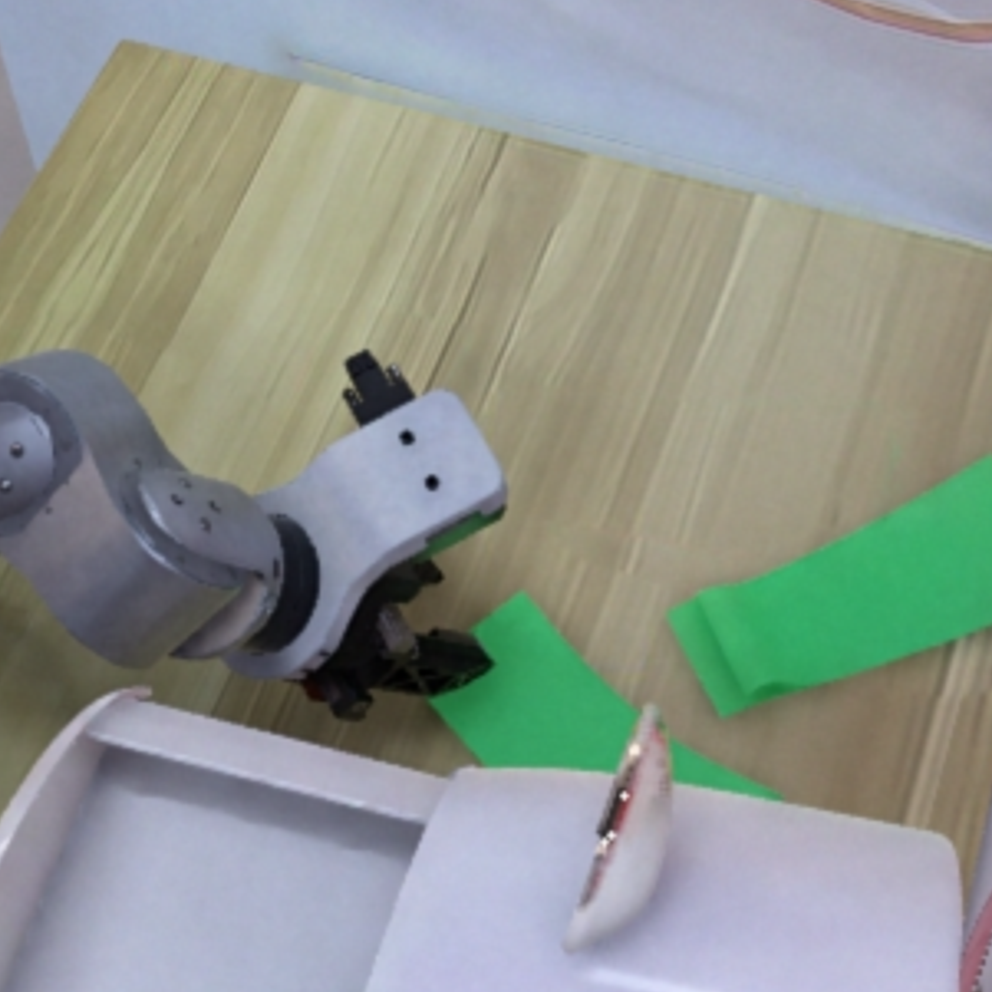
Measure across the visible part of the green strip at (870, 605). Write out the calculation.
True size ≈ 5.6 cm
Opposite edges: (840, 540), (896, 658)
Apparent size = √((896 − 840)² + (658 − 540)²) = 131 px
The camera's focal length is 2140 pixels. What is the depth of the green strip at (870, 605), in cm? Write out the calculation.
Depth = focal length × true size / apparent size = 2140 × 5.6 / 131 = 91.5 cm
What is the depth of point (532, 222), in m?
0.971
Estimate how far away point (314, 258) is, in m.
0.960
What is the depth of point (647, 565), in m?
0.874
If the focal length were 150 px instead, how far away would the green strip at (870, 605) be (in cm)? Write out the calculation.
Depth = focal length × true size / apparent size = 150 × 5.6 / 131 = 6.4 cm
